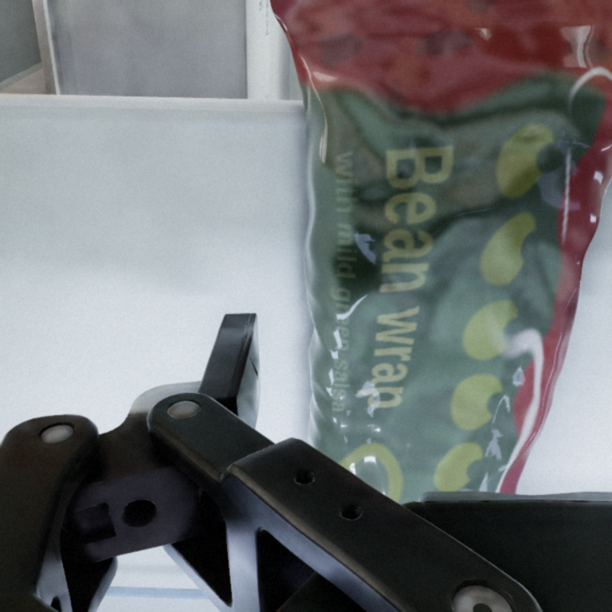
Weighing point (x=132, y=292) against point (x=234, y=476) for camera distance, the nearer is point (x=234, y=476).
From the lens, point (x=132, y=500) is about 0.109 meters away.
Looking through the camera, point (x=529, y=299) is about 0.159 meters away.
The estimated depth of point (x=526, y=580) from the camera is 0.082 meters.
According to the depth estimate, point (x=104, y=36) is 0.257 meters from the camera.
